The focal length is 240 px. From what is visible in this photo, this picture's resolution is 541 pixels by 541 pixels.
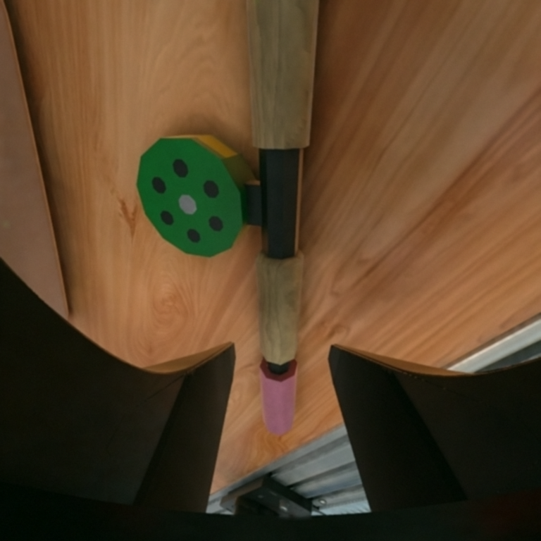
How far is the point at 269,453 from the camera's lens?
0.272 metres

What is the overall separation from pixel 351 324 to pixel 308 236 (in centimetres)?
6.0

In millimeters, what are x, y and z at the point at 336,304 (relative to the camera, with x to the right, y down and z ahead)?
(37, 19, 137)

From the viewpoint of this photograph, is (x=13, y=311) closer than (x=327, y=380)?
Yes

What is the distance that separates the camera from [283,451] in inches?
10.19

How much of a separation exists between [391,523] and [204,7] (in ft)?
0.438

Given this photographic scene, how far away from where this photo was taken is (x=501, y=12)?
6.8 cm

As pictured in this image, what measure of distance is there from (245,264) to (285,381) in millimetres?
78

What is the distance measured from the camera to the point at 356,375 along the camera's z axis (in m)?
0.087

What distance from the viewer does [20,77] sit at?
11.7 cm

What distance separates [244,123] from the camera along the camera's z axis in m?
0.102

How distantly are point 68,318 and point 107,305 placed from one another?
7.4cm

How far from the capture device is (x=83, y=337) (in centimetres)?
2.7

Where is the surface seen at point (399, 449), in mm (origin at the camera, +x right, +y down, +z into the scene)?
(33, 46, 62)

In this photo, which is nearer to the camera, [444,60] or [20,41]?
[444,60]

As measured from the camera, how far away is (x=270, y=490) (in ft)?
0.958

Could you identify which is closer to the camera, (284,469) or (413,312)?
(413,312)
